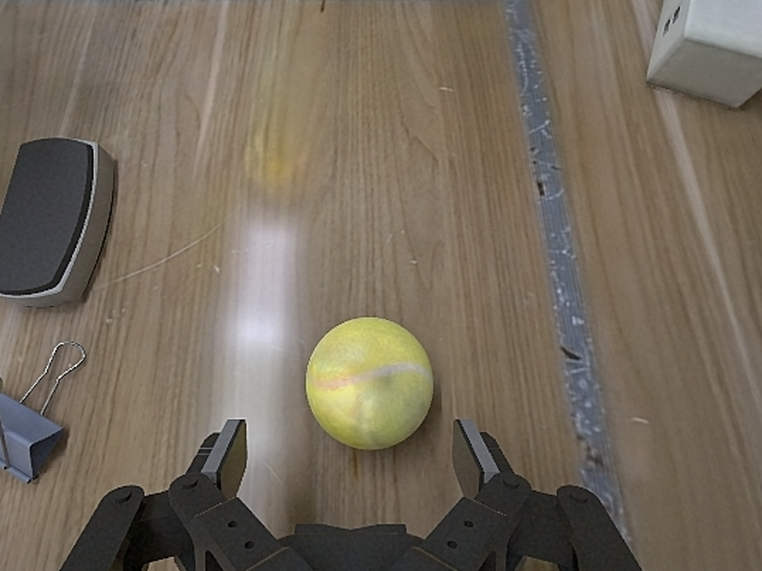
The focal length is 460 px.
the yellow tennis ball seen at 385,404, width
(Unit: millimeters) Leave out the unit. 63
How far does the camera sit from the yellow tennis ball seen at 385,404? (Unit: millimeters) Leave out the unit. 207
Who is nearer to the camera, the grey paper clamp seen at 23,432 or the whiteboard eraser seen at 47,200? grey paper clamp
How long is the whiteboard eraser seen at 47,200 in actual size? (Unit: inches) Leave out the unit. 4.4
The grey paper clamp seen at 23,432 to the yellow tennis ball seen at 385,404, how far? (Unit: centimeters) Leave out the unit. 19.8
